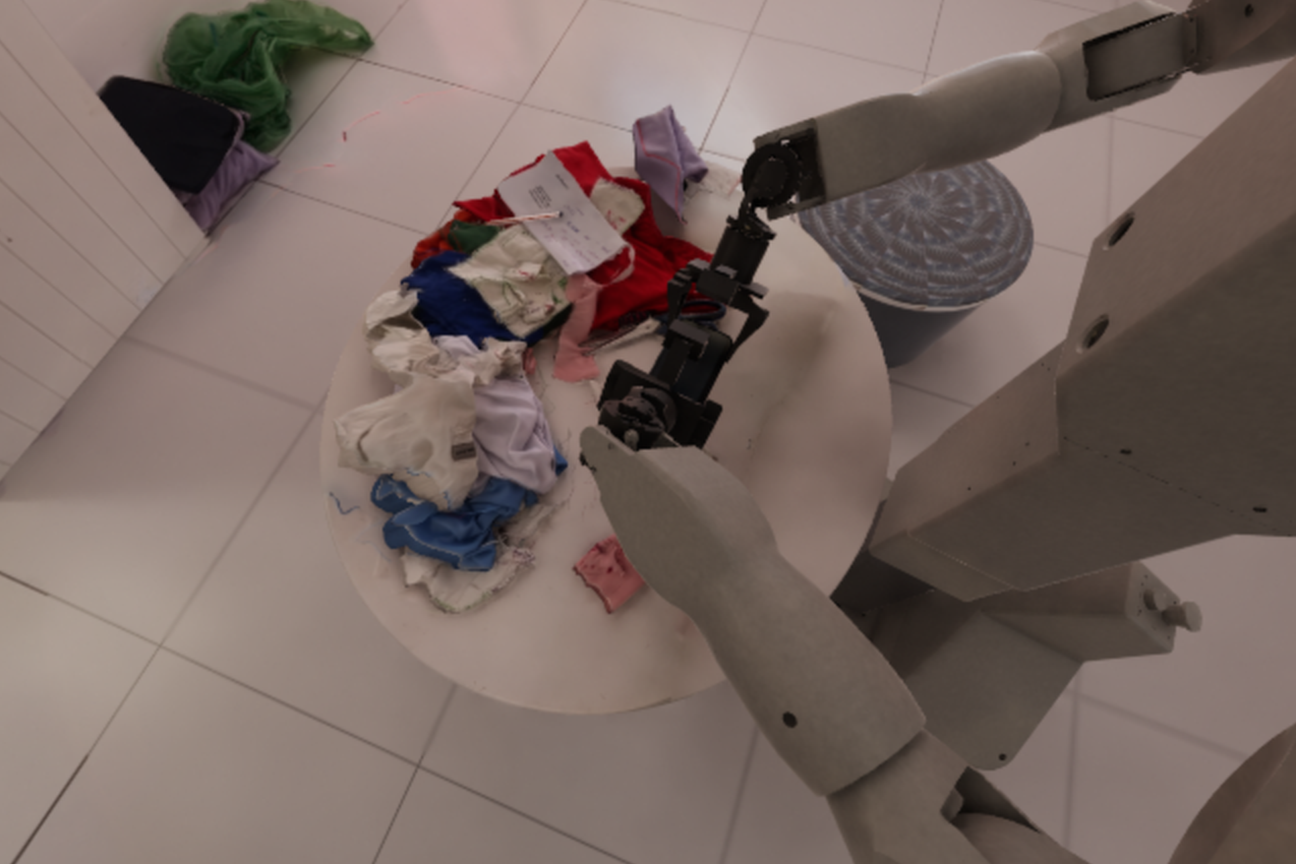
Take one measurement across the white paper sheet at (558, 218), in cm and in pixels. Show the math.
True size ≈ 10.4 cm
Endpoints: (536, 237), (585, 197)
Size in the image = √((585 - 536)² + (237 - 197)²) = 63 px
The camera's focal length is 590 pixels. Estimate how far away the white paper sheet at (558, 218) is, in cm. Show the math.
Distance from the camera = focal length · true size / size in the image = 590 · 10.4 / 63 = 97.4 cm
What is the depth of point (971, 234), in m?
1.41
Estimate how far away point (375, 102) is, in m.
2.08
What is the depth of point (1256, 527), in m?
0.49
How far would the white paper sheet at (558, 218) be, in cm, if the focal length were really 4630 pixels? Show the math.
Distance from the camera = focal length · true size / size in the image = 4630 · 10.4 / 63 = 764.3 cm
